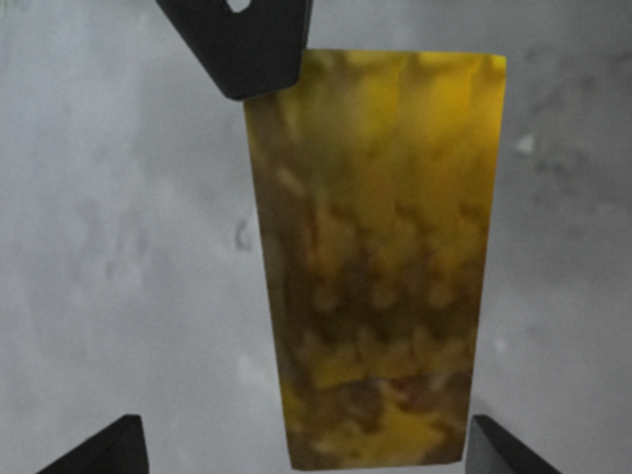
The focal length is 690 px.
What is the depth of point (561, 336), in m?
0.29
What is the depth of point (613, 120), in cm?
27.6
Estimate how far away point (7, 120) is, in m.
0.54
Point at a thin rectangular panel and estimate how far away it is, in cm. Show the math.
Pixel: (356, 359)
Opposite edges: (364, 468), (375, 50)
Apparent span = √((375 - 364)² + (468 - 50)²) = 418 px
Physical span ≈ 8.6 cm
Depth = focal length · physical span / apparent span = 690 · 8.6 / 418 = 14.2 cm
